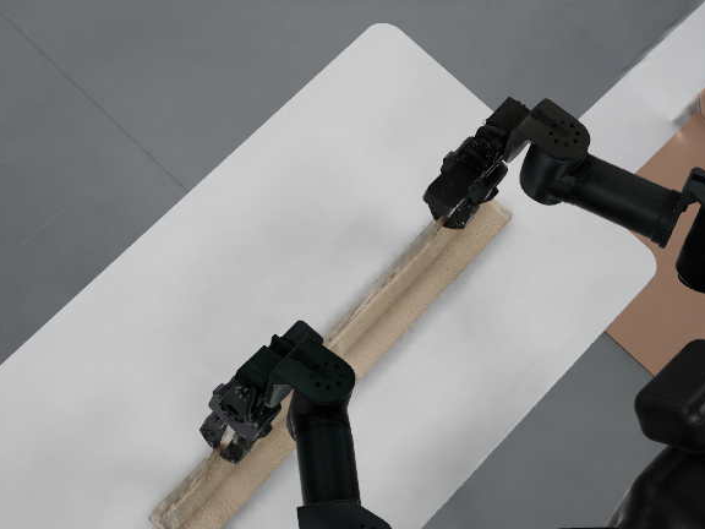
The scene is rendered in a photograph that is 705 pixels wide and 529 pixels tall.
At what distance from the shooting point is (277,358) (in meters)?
4.028

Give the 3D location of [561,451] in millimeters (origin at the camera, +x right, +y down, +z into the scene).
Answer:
(370, 331, 5421)

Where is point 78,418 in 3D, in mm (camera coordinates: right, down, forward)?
(-383, 215, 4289)

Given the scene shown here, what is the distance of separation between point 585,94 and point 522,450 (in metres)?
0.787

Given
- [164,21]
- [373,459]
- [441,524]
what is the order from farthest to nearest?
[164,21]
[441,524]
[373,459]

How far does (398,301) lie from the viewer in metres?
4.504

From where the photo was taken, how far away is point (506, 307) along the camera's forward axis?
15.067ft

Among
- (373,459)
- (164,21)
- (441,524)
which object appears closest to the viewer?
(373,459)

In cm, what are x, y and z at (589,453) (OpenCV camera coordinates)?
(42.1, 33.6, 543.5)

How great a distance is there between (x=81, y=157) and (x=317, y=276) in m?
1.031

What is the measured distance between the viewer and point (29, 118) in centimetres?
544.1

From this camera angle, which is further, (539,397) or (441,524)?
(441,524)

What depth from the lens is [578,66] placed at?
5.845 m

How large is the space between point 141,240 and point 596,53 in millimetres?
1659

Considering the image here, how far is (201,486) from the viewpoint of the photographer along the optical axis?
4.240 m

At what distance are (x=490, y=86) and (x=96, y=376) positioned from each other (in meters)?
1.640

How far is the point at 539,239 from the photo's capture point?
4.669m

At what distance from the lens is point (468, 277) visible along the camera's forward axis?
4598 millimetres

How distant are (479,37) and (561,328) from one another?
131.9cm

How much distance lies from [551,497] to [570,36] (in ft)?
3.250

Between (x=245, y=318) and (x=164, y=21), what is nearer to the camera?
(x=245, y=318)

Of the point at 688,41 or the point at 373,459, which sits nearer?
the point at 373,459

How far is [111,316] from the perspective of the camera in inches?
172.49
